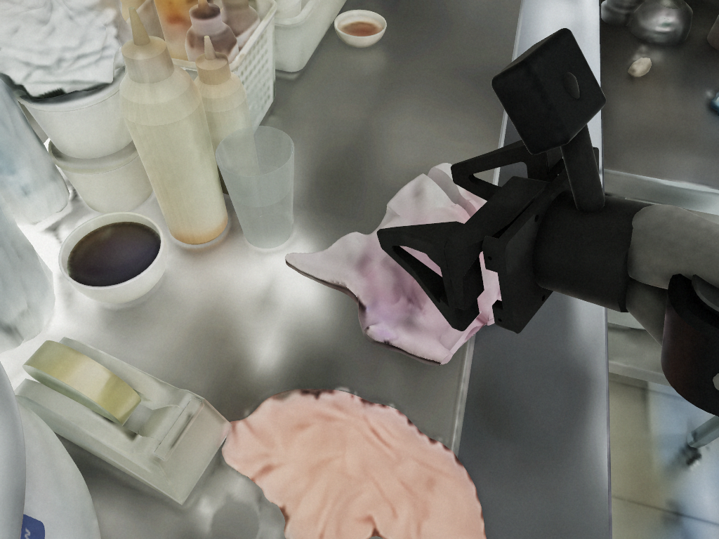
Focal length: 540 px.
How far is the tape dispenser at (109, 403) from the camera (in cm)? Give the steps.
Actual size ≈ 17.5 cm
Edge pixels: (29, 357), (210, 461)
Apparent size = √((210 - 29)² + (461 - 357)²) = 209 px
Depth = focal length · actual size / apparent size = 540 · 17.5 / 209 = 45.2 cm
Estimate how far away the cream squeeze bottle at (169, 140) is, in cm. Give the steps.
Actual size ≈ 7.5 cm
Edge pixels: (138, 153), (207, 125)
Apparent size = √((207 - 138)² + (153 - 125)²) = 74 px
Depth = focal length · actual size / apparent size = 540 · 7.5 / 74 = 54.7 cm
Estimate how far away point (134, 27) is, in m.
0.464
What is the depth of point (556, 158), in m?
0.336
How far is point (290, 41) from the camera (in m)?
0.806
